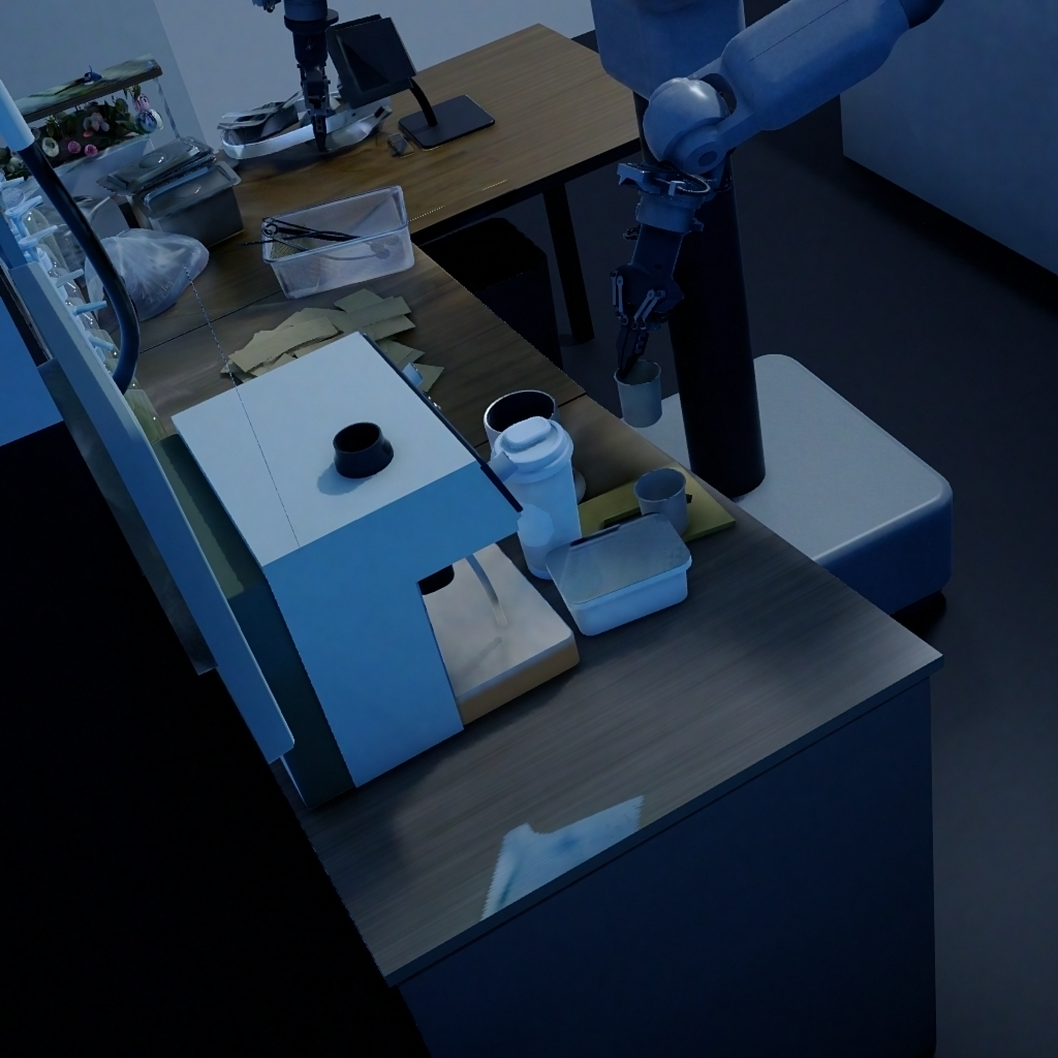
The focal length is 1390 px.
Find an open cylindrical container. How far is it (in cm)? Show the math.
Pixel: (639, 412)
Endpoints: (619, 394), (661, 393)
Apparent size = sqrt((661 - 619)**2 + (394 - 393)**2) = 42 px
Real size ~ 4.9 cm
Depth = focal length * real size / apparent size = 1390 * 4.9 / 42 = 162.2 cm
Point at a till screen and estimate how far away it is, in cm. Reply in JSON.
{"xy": [354, 56], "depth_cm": 247.2}
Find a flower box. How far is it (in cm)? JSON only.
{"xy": [138, 74], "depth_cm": 242.8}
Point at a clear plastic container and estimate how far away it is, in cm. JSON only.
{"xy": [389, 253], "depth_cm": 220.2}
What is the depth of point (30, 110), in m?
2.400
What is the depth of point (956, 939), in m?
1.993
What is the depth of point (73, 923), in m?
2.329
